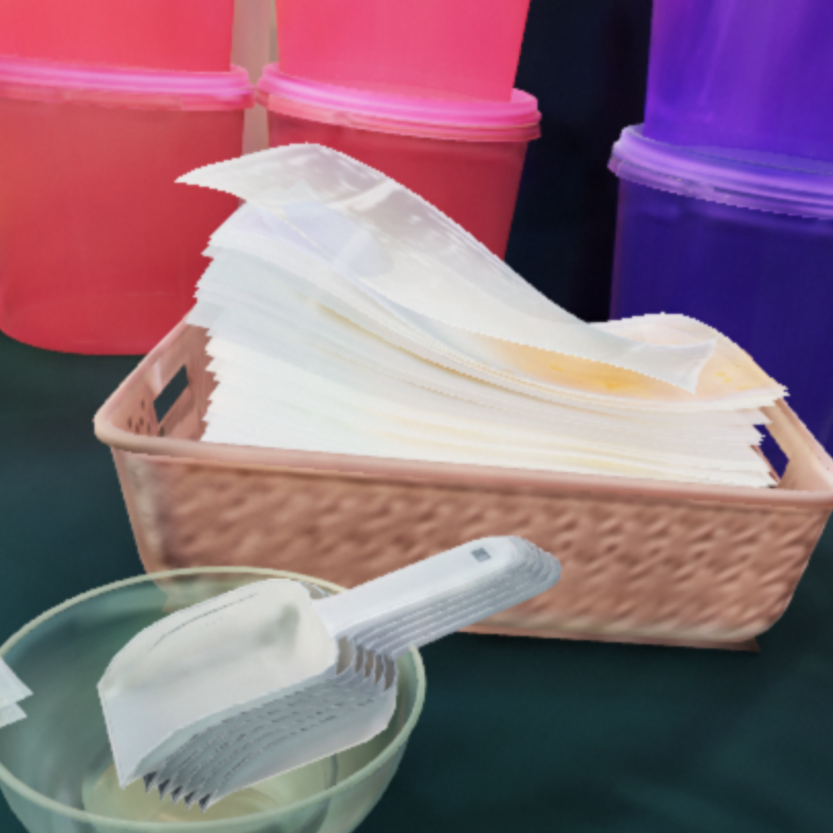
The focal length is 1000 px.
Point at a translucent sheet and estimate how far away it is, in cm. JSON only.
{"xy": [417, 245], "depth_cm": 49.3}
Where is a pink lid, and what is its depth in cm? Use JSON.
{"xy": [97, 81], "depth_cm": 62.0}
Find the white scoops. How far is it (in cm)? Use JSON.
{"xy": [290, 747], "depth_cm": 29.0}
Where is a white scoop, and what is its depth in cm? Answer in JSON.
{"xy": [249, 639], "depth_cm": 32.3}
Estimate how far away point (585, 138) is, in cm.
82.2
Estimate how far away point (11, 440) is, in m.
0.572
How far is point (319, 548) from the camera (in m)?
0.408
